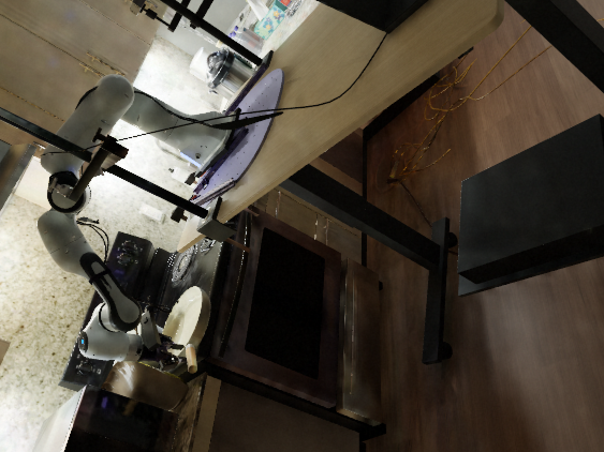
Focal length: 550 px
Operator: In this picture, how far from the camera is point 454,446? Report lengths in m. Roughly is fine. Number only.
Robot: 2.0
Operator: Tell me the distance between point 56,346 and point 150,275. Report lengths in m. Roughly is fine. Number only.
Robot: 0.5
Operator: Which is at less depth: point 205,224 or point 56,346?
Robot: point 205,224
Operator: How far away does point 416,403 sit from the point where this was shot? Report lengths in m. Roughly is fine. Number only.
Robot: 2.2
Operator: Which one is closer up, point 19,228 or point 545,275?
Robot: point 545,275
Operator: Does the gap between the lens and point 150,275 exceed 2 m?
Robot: yes
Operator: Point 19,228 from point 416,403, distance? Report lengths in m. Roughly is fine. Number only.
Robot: 1.8
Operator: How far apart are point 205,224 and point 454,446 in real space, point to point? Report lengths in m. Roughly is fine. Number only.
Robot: 1.2
